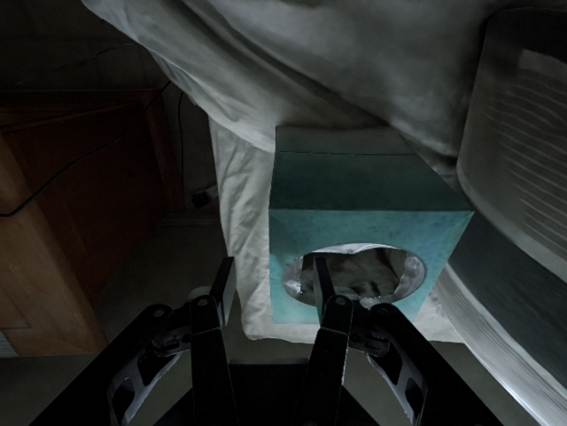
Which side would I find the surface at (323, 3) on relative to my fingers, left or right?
right
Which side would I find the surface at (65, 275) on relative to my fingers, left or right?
left
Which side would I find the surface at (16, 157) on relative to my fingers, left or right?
left
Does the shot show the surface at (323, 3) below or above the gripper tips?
Above
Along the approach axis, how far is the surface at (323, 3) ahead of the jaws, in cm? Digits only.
9.2
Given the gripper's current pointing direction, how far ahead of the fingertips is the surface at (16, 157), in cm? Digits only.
22.9
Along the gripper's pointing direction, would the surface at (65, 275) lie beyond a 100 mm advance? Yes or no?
Yes
